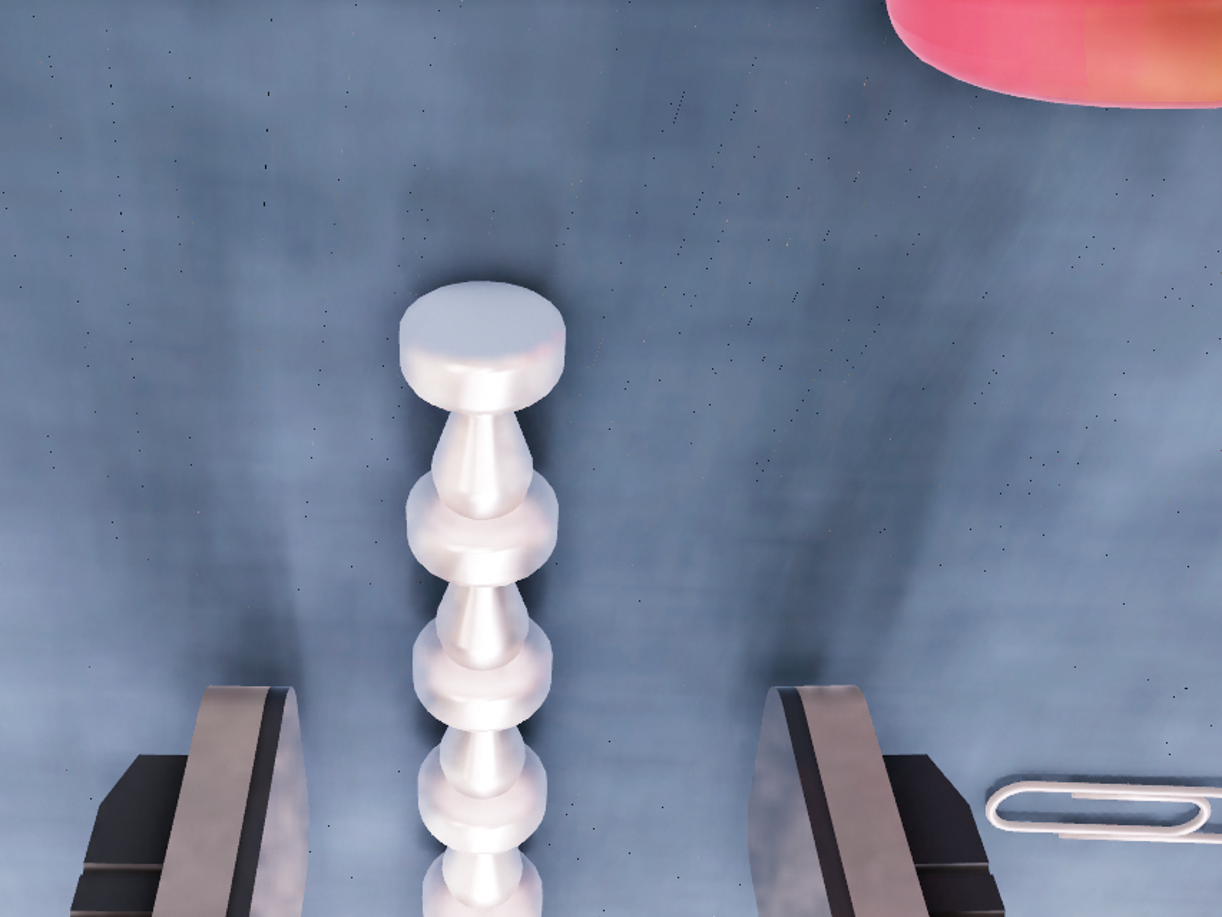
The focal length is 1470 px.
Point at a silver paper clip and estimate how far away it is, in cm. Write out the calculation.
Pixel: (1146, 833)
Opposite edges: (985, 807), (1210, 815)
Size in the image = √((1210 - 985)² + (815 - 807)²) = 225 px
Real size ≈ 2.2 cm
Distance = focal length · real size / size in the image = 1470 · 2.2 / 225 = 14.4 cm
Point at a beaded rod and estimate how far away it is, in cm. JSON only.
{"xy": [513, 366], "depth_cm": 9.7}
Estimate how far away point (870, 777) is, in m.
0.109
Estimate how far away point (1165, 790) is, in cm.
13.9
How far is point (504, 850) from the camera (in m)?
0.128
